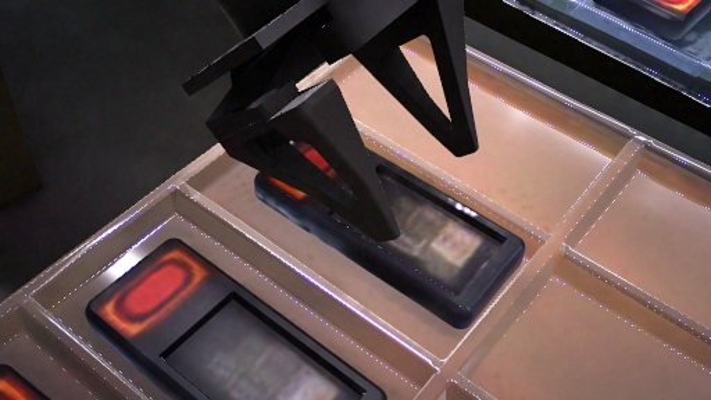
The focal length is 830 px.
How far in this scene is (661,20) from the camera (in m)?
0.436

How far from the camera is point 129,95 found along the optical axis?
4.950ft

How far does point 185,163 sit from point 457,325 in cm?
110.1

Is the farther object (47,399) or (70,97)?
(70,97)

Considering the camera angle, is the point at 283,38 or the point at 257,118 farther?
the point at 283,38

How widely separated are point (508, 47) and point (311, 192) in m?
1.380

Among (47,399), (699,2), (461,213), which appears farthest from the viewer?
(699,2)

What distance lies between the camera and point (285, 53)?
0.352 metres

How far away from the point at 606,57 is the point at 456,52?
133 millimetres

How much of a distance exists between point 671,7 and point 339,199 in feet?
0.721

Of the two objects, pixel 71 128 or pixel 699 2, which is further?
pixel 71 128

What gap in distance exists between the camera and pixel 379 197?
33.1cm

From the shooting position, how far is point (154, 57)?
1.581m

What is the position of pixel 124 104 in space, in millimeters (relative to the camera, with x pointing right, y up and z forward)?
(-417, 171, 1491)

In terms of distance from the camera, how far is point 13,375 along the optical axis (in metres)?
0.326

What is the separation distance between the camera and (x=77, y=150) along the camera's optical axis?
55.55 inches

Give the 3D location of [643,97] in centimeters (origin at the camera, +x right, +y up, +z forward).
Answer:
(15.7, 5.6, 45.2)

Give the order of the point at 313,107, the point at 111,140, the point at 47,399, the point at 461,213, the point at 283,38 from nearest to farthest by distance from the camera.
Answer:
the point at 313,107, the point at 47,399, the point at 283,38, the point at 461,213, the point at 111,140

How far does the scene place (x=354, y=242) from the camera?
14.82 inches

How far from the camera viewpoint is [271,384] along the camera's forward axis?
1.094ft

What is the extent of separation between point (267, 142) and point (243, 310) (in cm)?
7.4

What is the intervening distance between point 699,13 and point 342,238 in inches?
9.12

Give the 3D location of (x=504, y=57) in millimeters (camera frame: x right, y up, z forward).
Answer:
(295, 281, 1634)
